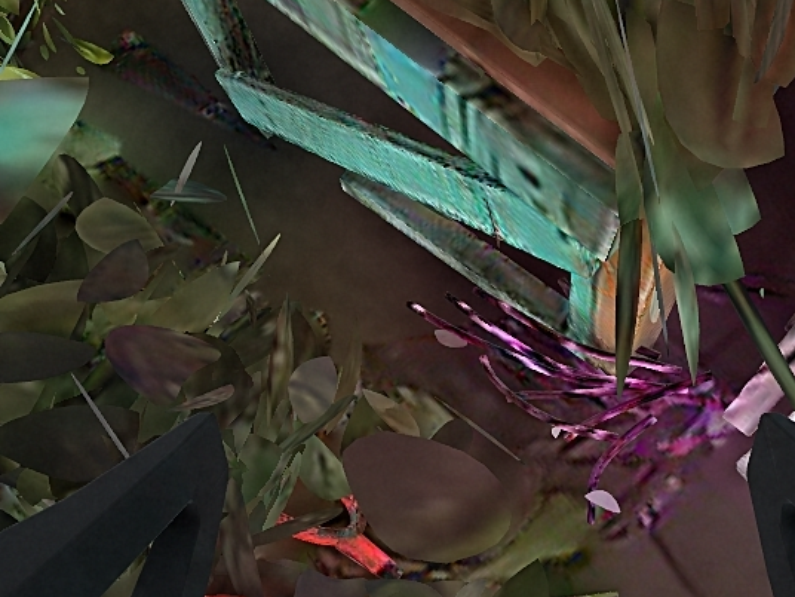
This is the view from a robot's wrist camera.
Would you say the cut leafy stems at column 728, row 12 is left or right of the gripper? right
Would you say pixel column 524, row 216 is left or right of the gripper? right
